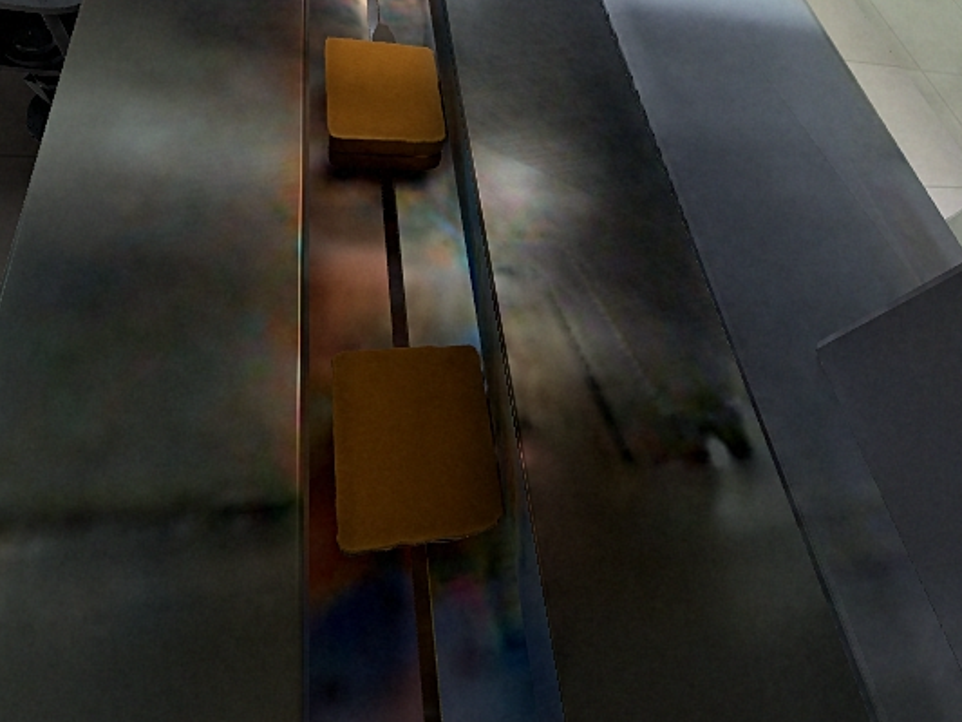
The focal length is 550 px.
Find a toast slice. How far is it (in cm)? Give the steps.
Position in the image: (434, 440)
Endpoints: (401, 347), (421, 542)
Size in pixels = sqrt((421 - 401)^2 + (542 - 347)^2) = 196 px
Actual size: about 8.4 cm
Distance = focal length * actual size / size in pixels = 550 * 8.4 / 196 = 23.6 cm
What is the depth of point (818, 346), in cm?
34.6
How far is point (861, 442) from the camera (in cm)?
31.8
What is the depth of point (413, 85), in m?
0.343
